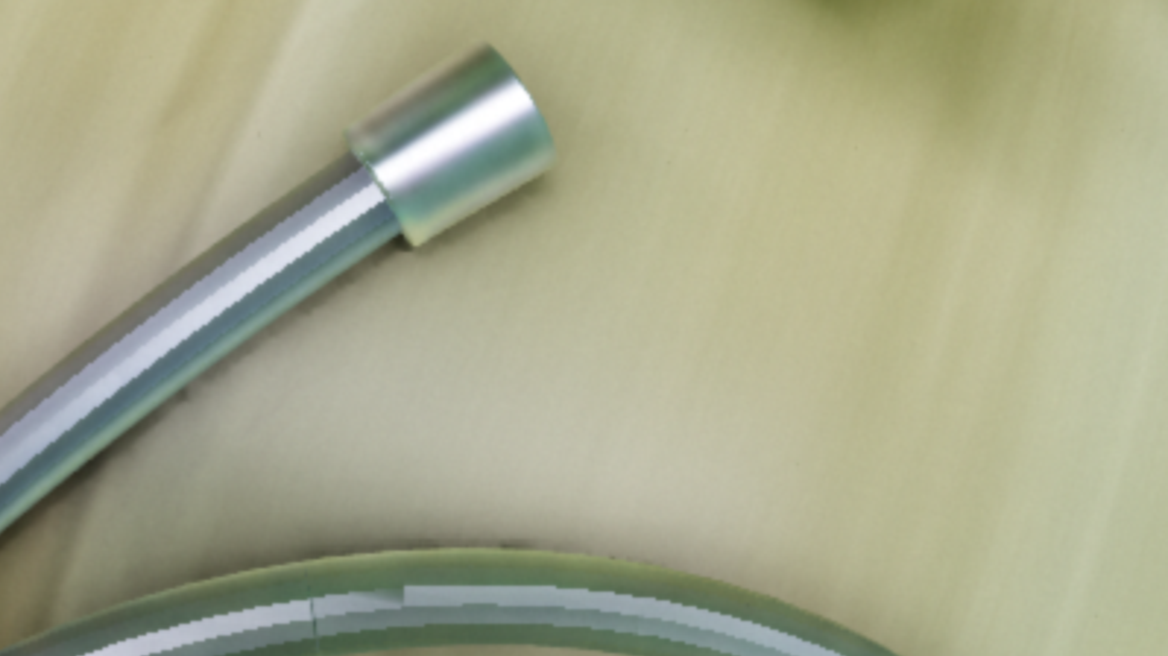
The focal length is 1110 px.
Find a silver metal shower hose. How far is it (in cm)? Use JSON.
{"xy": [592, 604], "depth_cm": 16.4}
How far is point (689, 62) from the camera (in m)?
0.184
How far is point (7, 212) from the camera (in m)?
0.165
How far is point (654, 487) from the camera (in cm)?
18.2
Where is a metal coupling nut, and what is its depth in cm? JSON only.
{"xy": [440, 115], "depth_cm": 15.3}
